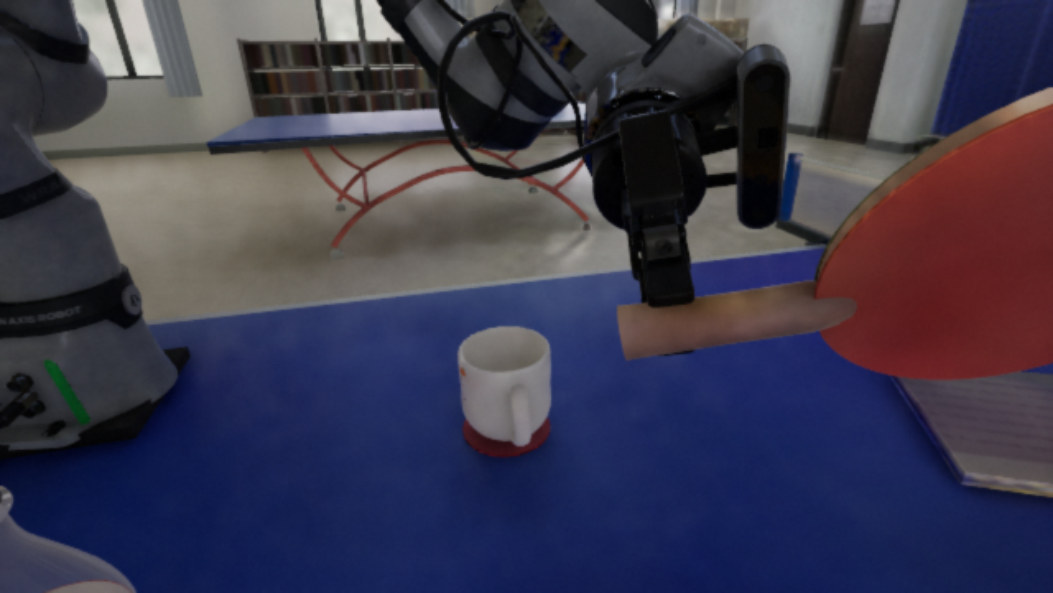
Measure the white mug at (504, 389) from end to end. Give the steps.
True span ≈ 11.6 cm
Edges: (504, 326), (504, 441)
Span in pixels = 441 − 326 = 115 px
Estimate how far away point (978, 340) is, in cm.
24.1
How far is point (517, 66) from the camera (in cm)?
40.4
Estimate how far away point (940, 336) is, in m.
0.240
